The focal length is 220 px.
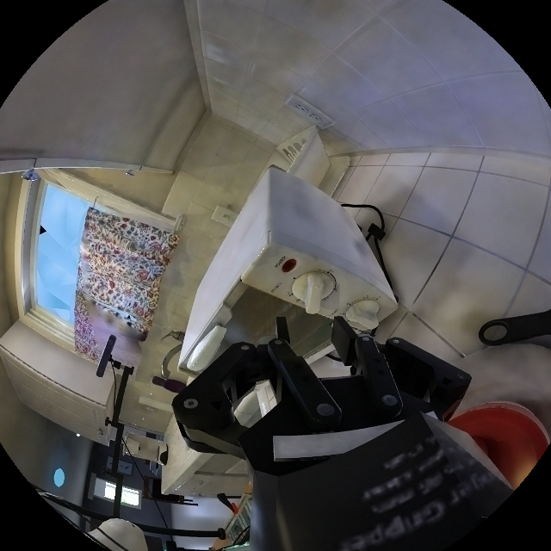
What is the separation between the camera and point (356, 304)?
0.223 m

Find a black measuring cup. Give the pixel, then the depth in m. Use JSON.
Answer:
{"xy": [514, 329], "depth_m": 0.097}

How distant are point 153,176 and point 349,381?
3.283 feet

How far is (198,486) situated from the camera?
855mm

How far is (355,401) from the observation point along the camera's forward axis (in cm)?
7.5

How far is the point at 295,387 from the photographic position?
78mm

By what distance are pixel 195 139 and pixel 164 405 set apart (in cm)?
138.8

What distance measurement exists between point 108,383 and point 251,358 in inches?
60.41

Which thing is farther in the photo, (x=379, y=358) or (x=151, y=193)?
(x=151, y=193)

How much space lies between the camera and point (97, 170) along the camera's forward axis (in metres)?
0.690

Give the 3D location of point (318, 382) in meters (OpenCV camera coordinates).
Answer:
(0.017, 0.042, 0.080)

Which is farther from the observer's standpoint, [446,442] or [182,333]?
[182,333]

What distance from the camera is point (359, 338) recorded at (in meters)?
0.122

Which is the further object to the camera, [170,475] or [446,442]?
[170,475]

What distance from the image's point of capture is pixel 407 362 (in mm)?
111

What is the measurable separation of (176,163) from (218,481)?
5.377 ft

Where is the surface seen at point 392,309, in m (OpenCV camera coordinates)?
(0.139, 0.041, 0.238)

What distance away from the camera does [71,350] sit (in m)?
0.962
